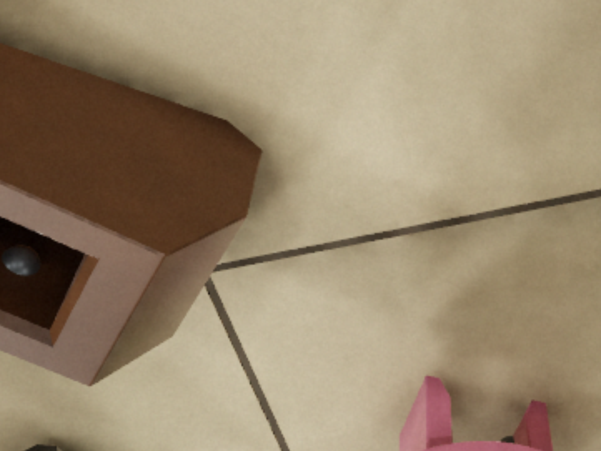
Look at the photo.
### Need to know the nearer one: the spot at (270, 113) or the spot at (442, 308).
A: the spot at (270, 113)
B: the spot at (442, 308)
A

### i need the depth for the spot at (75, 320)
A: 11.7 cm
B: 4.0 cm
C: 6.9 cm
A

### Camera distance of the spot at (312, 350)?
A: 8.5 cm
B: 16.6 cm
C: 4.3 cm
B

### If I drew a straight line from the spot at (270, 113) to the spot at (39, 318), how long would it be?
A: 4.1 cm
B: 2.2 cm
A

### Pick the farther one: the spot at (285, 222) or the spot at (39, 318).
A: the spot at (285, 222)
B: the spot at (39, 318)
A

